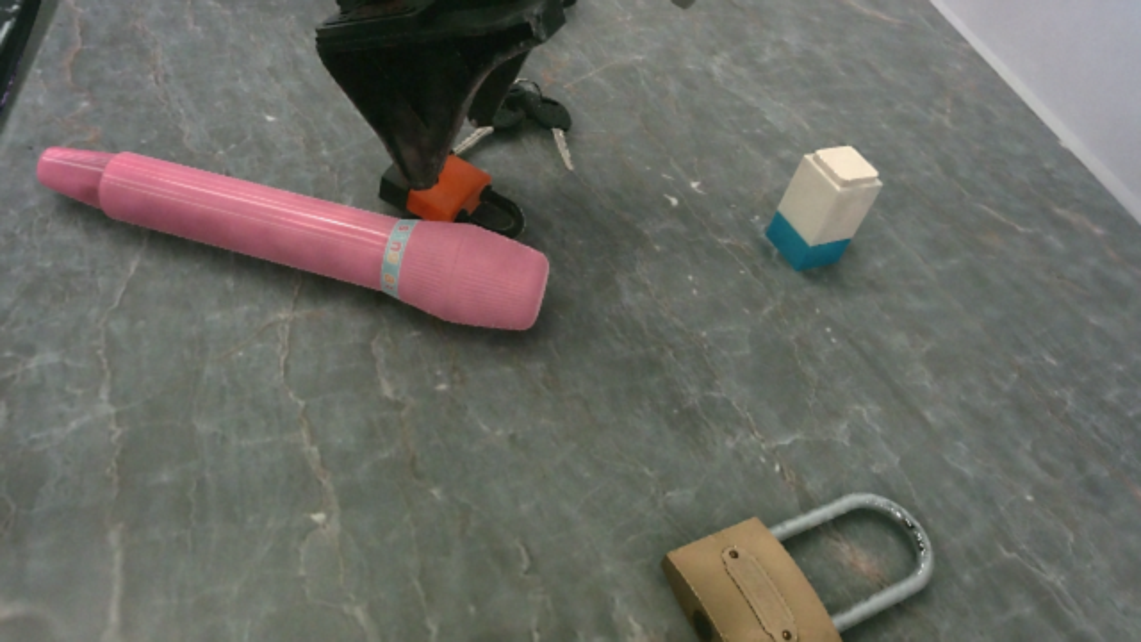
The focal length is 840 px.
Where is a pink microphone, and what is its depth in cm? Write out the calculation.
Location: (207, 211)
Opposite edges: (41, 184), (543, 290)
Apparent size = √((543 - 41)² + (290 - 184)²) = 513 px
Actual size ≈ 23.6 cm
Distance from the camera = focal length · actual size / apparent size = 840 · 23.6 / 513 = 38.6 cm
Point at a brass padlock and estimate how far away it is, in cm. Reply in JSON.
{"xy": [740, 580], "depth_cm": 31.2}
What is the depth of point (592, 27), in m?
0.620
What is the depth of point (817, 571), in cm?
34.2
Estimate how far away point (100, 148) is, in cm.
42.6
